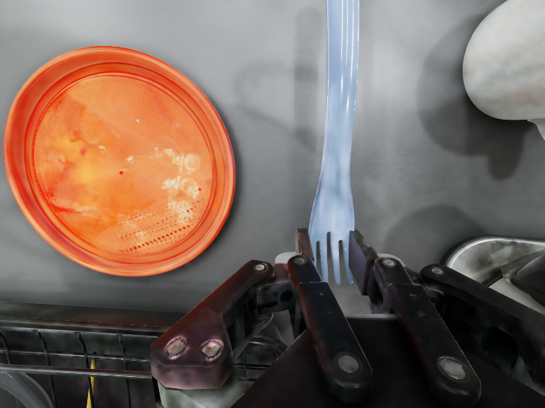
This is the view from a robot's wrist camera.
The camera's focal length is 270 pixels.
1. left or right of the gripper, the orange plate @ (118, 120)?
left
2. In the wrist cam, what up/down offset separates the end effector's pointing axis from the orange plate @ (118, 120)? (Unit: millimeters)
72 up
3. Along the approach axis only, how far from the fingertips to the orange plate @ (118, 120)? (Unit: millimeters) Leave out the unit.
37
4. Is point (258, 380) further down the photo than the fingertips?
yes
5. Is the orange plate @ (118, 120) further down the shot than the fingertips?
no
